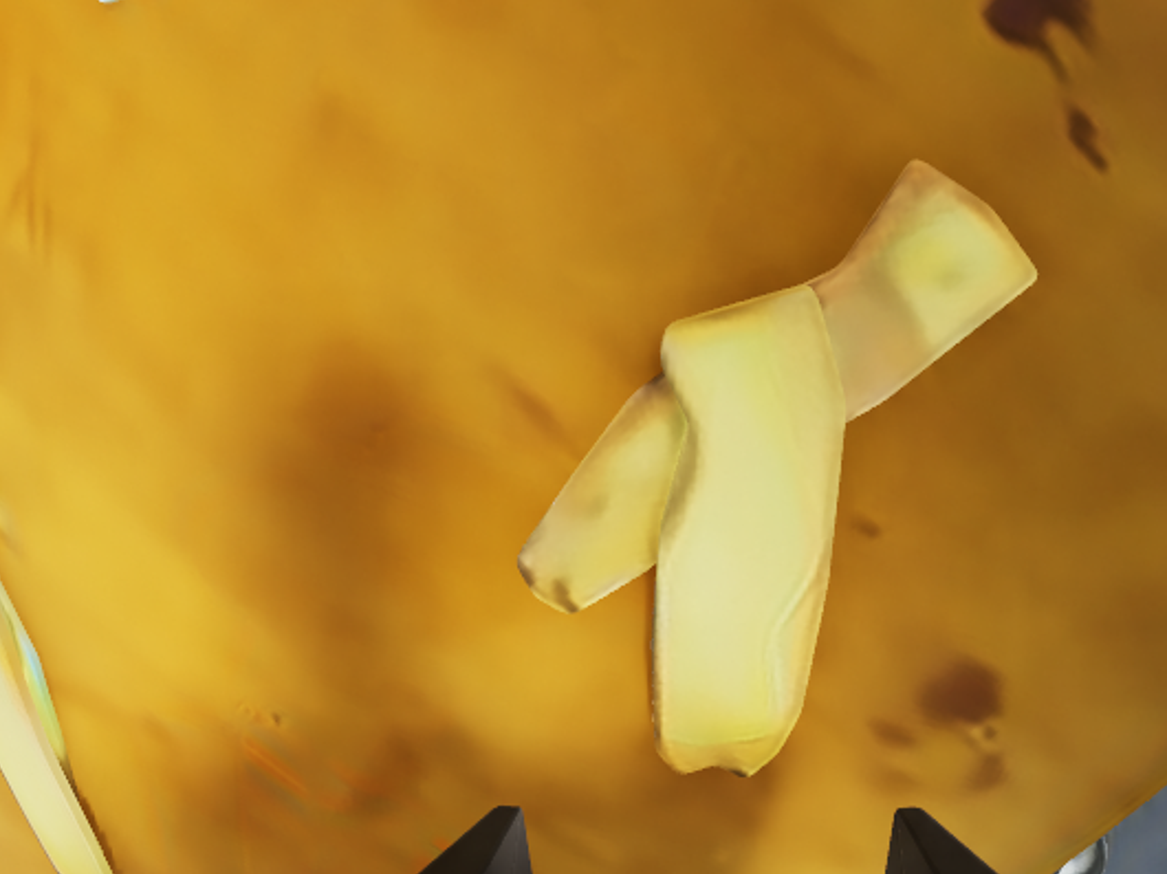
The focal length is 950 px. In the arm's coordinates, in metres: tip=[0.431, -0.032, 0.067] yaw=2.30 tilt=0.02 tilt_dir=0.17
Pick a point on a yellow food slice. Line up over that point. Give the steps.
Yellow food slice: pixel (782, 419)
Where the gripper would land: (710, 694)
Error right in the picture ≈ 0.009 m
Error up in the picture ≈ 0.043 m
Picture right, in the arm's axes = (cos(yaw), sin(yaw)) = (cos(2.30), sin(2.30)) = (-0.666, 0.746)
Picture up, in the arm's axes = (-sin(yaw), cos(yaw)) = (-0.746, -0.666)
Move = error right · picture right + error up · picture up = 0.009 · (-0.666, 0.746) + 0.043 · (-0.746, -0.666) = (-0.038, -0.022) m
Target = tip + move = (0.431, -0.032) + (-0.038, -0.022) = (0.393, -0.054) m
Length of the move = √((-0.038)² + (-0.022)²) = 0.044 m
Lined up to begin with (within 0.02 m)? 0.044 ≥ 0.02, so no
